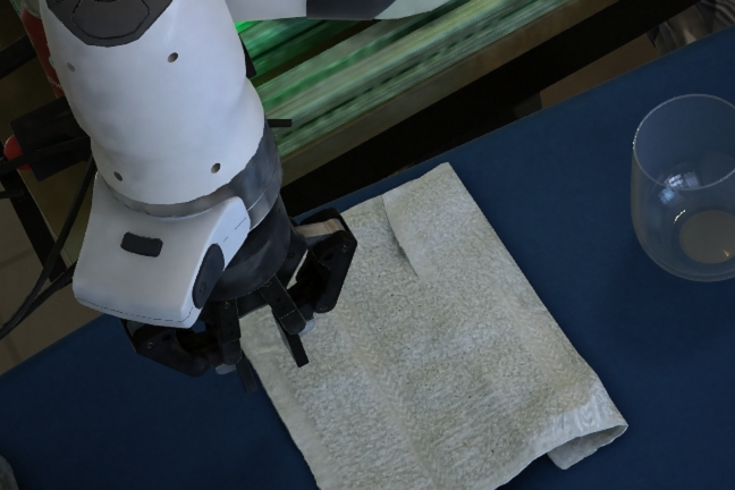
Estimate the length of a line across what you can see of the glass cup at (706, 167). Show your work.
True size ~ 11.0 cm
Opposite edges: (706, 94), (706, 281)
Size in the image = 281 - 94 = 187 px
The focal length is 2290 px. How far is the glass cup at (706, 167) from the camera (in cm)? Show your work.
Depth = focal length * true size / size in the image = 2290 * 11.0 / 187 = 134.7 cm
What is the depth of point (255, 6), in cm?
111.5
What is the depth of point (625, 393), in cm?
134.1
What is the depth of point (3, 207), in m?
2.634
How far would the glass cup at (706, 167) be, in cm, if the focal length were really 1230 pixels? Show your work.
Depth = focal length * true size / size in the image = 1230 * 11.0 / 187 = 72.4 cm
